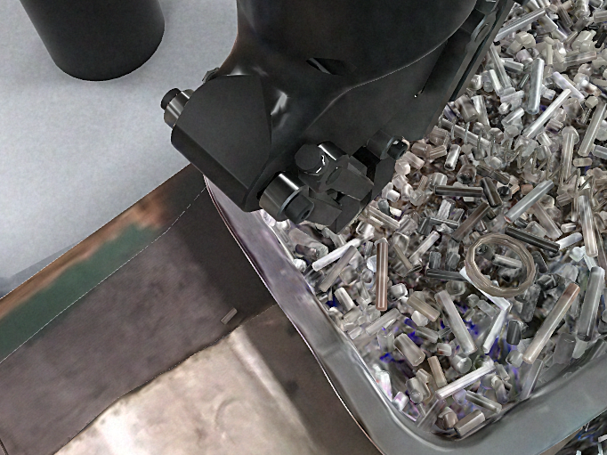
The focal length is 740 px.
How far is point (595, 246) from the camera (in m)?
0.280
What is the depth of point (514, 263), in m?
0.282
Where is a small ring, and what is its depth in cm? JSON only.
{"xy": [527, 260], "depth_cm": 28.1}
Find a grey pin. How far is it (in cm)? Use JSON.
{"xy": [447, 308], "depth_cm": 27.6}
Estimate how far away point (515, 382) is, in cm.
27.8
